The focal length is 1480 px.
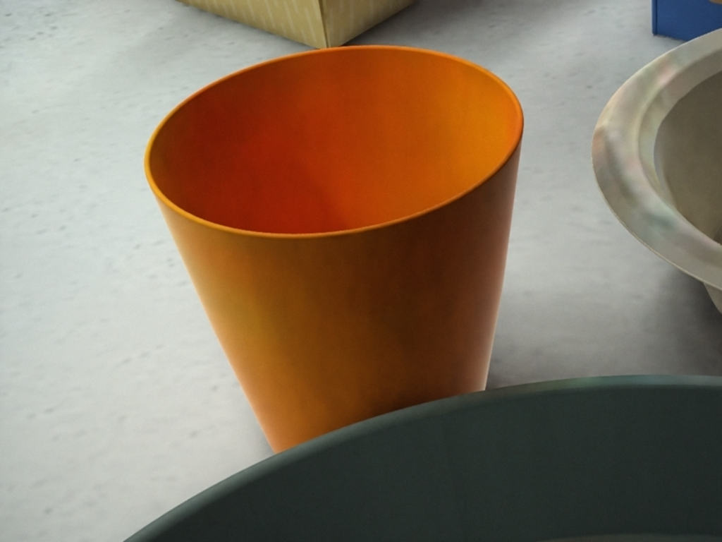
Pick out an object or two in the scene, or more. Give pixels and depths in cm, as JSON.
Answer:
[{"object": "orange cup", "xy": [324, 269], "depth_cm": 28.4}]

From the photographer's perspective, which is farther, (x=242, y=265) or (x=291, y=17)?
(x=291, y=17)

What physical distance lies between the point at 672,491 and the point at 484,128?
9.0 cm

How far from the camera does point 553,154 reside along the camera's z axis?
0.444 m

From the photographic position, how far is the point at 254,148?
0.346 m

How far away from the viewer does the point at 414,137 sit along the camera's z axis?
34.7 centimetres

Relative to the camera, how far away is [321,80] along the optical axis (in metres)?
0.346

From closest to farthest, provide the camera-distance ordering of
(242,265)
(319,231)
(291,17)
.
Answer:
(242,265)
(319,231)
(291,17)

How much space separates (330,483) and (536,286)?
117 millimetres

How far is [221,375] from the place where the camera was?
37.4 centimetres

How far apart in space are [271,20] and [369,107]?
0.629ft

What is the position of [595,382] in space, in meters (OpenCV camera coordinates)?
(0.047, 0.022, 0.296)

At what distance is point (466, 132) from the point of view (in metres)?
0.336

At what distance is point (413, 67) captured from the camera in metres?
0.340

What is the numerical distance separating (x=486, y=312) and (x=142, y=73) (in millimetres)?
244

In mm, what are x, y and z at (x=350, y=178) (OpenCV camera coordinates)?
(-3, -22, 356)

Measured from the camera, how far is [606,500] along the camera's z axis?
30.0cm

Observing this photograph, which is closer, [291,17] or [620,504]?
[620,504]
